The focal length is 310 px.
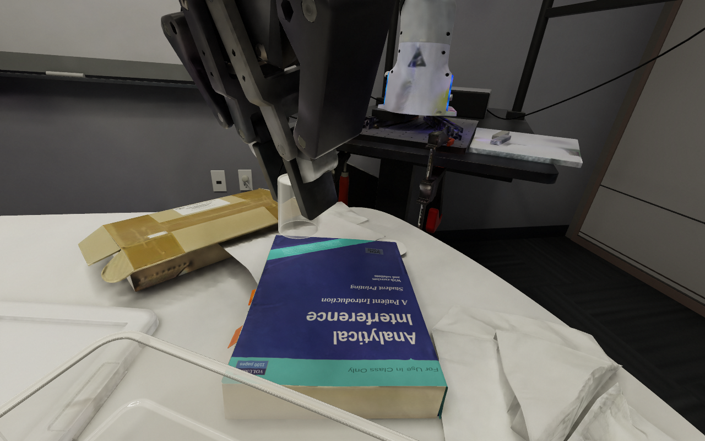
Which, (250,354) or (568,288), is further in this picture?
(568,288)

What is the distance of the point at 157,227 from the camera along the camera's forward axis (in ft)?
1.381

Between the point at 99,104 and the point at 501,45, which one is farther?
the point at 501,45

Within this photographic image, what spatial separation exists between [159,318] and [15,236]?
1.131 ft

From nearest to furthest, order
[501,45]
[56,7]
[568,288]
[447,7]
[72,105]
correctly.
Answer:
[447,7] < [56,7] < [72,105] < [501,45] < [568,288]

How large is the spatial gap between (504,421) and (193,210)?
48.2 centimetres

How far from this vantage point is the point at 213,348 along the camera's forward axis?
1.058 ft

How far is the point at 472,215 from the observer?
6.519ft

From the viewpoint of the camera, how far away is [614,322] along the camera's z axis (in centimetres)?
145.6

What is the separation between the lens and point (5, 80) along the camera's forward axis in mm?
1201

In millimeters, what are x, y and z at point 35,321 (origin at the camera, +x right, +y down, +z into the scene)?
(-340, 108, 330)

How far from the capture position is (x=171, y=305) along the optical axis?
37.4cm

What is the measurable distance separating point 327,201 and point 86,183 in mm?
1757

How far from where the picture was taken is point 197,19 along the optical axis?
12.0cm

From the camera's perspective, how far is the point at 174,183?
1508mm

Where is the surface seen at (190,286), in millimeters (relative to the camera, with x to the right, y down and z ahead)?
(-214, 87, 407)

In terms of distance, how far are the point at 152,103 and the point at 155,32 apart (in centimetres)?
28.2
